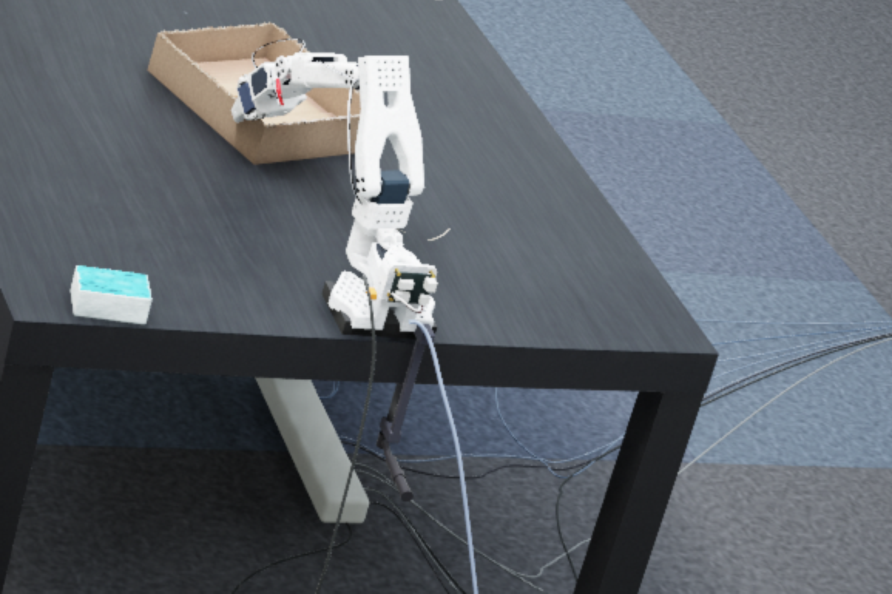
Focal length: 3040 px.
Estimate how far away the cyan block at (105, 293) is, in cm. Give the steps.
True size ≈ 8.0 cm
Edge pixels: (71, 289), (151, 300)
Size in the image = √((151 − 71)² + (300 − 289)²) = 81 px
Distance from the camera = focal length × true size / size in the image = 3040 × 8.0 / 81 = 300.2 cm
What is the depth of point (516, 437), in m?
3.875
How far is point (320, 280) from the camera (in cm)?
315.2
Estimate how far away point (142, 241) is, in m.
3.128
